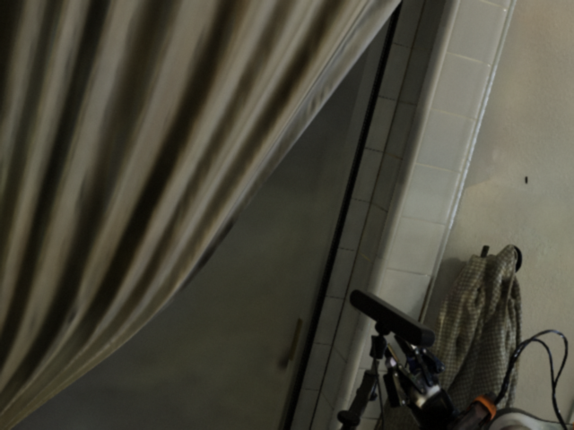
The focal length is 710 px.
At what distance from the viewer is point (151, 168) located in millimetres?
1148

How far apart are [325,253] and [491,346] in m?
0.375

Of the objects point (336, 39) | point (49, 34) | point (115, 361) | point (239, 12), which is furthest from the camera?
point (115, 361)

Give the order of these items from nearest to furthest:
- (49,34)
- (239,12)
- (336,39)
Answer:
(49,34) → (239,12) → (336,39)

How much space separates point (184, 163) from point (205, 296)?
1.243 feet

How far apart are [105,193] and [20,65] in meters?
0.226

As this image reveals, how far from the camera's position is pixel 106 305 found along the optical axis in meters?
1.154

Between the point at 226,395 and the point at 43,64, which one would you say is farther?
the point at 226,395

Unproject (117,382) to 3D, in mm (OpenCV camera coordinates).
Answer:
(-342, 336, 1421)

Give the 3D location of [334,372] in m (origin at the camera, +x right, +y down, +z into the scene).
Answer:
(0.102, 0.334, 1.501)

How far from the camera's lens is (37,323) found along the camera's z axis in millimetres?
1141

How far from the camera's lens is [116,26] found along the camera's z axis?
1063mm

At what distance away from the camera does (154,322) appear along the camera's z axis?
1.412 metres

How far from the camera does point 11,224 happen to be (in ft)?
3.533

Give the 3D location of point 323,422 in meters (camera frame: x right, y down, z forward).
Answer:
(0.078, 0.444, 1.513)

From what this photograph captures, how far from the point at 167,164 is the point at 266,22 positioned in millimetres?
280

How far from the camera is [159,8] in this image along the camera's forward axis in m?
1.076

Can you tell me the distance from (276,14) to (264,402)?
2.690 feet

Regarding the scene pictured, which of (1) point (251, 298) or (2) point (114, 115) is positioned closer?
(2) point (114, 115)

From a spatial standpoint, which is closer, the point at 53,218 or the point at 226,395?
the point at 53,218

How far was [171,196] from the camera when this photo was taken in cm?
115.2

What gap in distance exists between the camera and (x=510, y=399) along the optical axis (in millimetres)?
1408

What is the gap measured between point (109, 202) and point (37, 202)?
111 millimetres
